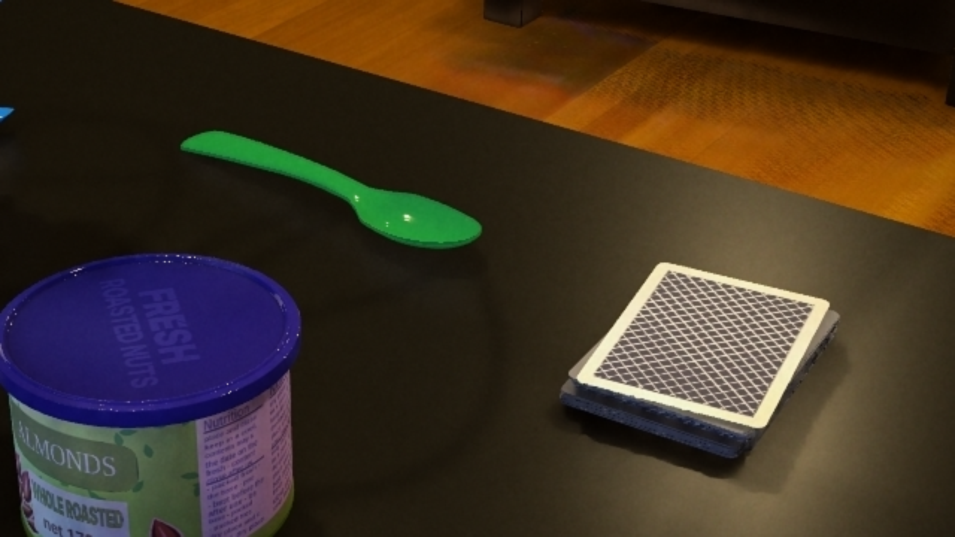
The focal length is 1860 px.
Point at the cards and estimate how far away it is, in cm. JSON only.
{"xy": [702, 330], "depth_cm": 63.4}
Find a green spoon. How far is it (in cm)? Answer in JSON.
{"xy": [411, 227], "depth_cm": 72.5}
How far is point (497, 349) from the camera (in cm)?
65.2
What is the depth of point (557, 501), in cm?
57.4
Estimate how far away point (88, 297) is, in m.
0.552
